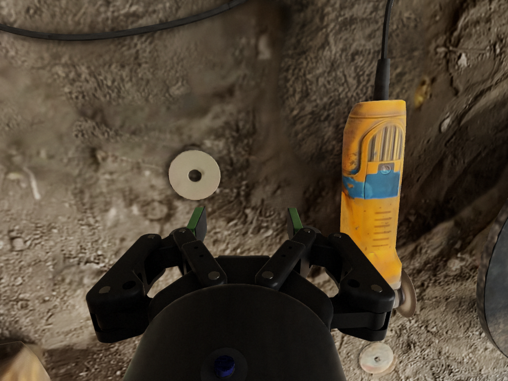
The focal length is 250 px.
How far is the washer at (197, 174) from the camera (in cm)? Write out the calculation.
Physical size ≈ 6.1 cm
Edge pixels: (168, 174), (220, 174)
Apparent size = 220 - 168 = 52 px
Distance = focal length × physical size / apparent size = 250 × 6.1 / 52 = 29.3 cm
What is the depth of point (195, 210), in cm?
20.3
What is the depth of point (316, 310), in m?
0.108
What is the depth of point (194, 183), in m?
0.309
